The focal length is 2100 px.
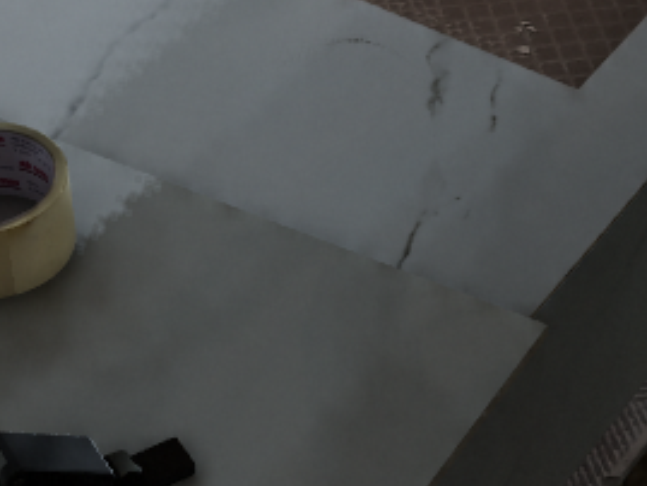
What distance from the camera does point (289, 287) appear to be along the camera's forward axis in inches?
43.78

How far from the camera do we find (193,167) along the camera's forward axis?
122.6 centimetres

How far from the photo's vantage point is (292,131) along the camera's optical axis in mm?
1253

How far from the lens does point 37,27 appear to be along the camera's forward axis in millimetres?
1315

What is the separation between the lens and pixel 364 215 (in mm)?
1202

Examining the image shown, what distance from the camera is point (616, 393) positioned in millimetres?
1350

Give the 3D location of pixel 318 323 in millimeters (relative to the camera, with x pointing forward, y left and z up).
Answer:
(1091, 2, -42)

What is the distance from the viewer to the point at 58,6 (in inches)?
52.45

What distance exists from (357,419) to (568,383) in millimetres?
251

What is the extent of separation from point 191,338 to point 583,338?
0.893 ft

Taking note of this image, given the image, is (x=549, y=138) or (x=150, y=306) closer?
(x=150, y=306)

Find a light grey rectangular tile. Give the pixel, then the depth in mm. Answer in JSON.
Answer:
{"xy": [347, 342], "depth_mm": 1080}

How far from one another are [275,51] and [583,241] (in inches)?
9.43

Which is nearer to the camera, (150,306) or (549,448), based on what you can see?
(150,306)

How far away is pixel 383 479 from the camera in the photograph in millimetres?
1009

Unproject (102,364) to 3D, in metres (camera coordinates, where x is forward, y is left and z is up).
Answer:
(1.070, 0.113, -0.062)

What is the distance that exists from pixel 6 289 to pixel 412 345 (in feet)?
0.71
